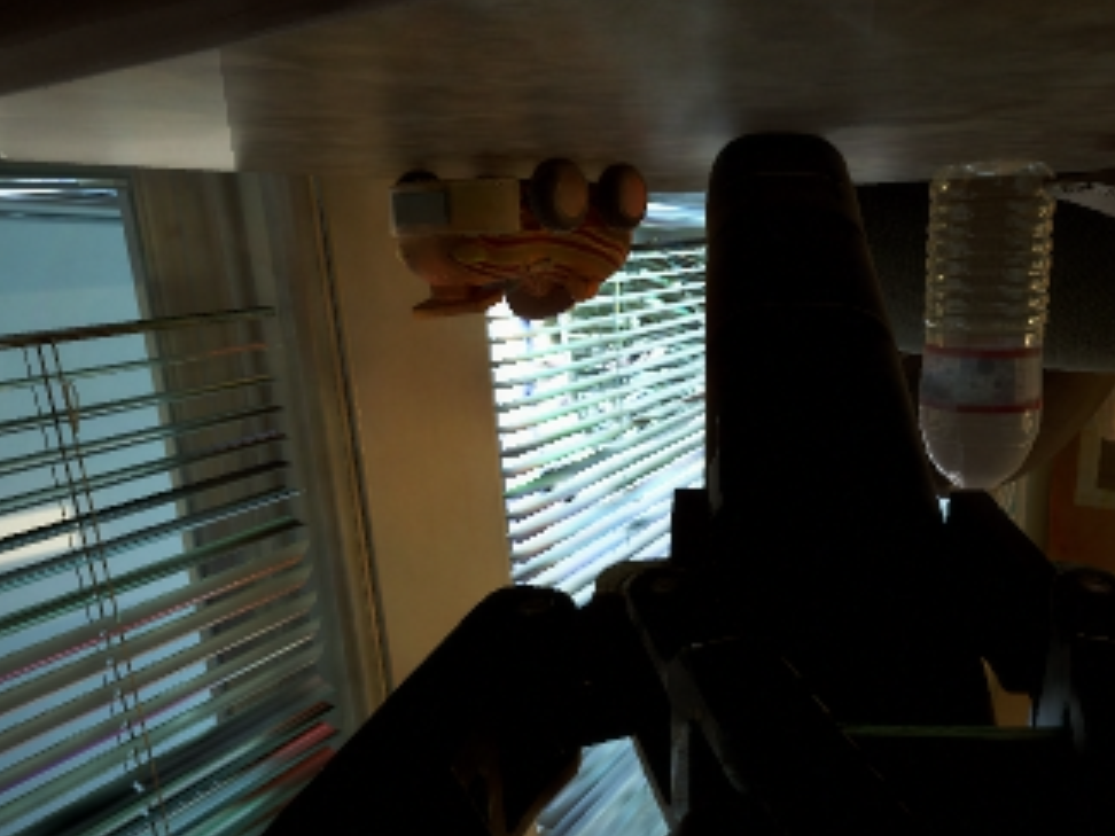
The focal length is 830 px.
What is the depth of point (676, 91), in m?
0.194
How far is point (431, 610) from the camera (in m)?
0.608
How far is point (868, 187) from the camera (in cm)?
64.0
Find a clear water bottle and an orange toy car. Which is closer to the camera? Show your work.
Clear water bottle: pixel (1006, 204), depth ~ 41.4 cm
Orange toy car: pixel (524, 239), depth ~ 34.8 cm
Compare the depths: 34.8 < 41.4
Closer to the camera: orange toy car
